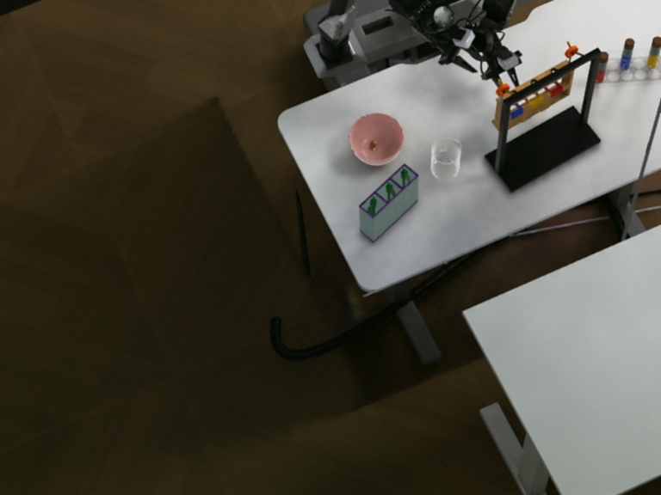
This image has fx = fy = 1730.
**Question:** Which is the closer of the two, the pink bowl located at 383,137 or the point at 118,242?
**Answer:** pink bowl located at 383,137

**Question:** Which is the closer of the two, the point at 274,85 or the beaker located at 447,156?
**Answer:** beaker located at 447,156

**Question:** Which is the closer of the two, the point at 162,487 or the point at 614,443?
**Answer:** point at 614,443

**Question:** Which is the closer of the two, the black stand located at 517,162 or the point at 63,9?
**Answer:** black stand located at 517,162

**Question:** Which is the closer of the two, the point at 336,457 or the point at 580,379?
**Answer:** point at 580,379

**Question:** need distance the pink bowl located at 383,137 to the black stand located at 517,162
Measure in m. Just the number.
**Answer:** 0.37

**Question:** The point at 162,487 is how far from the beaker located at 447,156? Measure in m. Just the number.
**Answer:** 1.31

